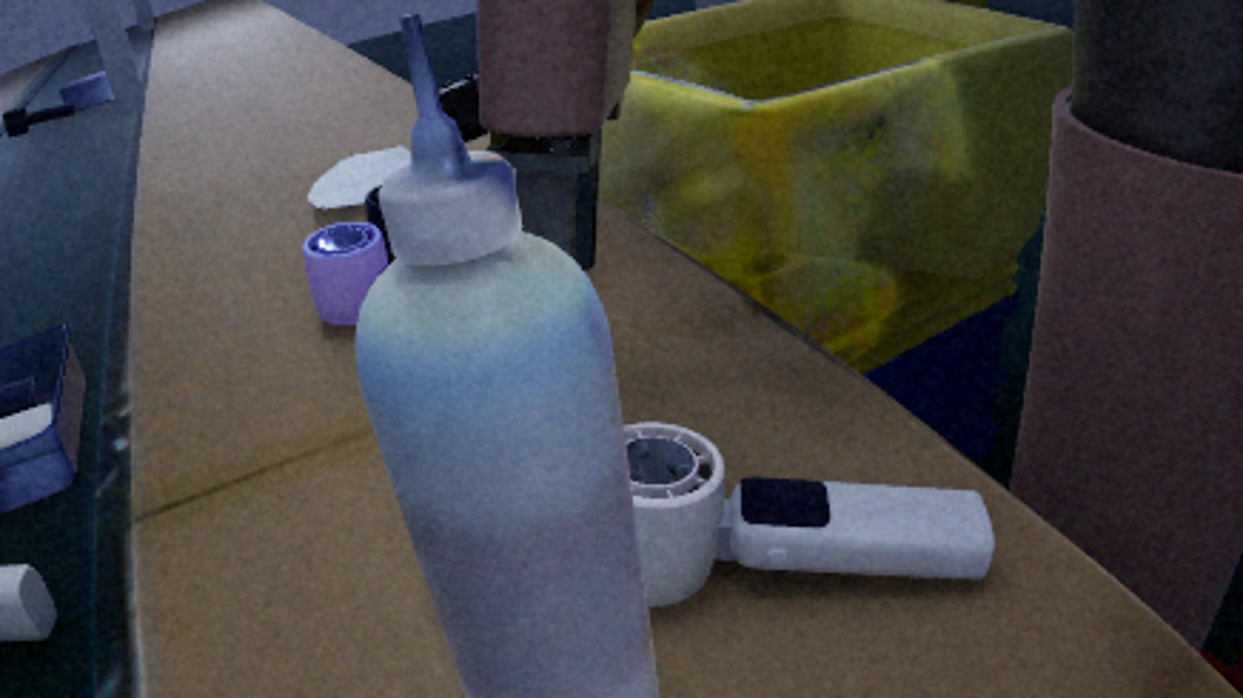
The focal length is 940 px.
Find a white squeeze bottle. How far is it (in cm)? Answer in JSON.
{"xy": [525, 542], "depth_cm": 22.9}
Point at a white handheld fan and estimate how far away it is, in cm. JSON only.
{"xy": [662, 491], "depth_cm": 34.0}
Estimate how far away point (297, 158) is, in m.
0.999
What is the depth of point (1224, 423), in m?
0.413
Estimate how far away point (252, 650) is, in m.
0.384
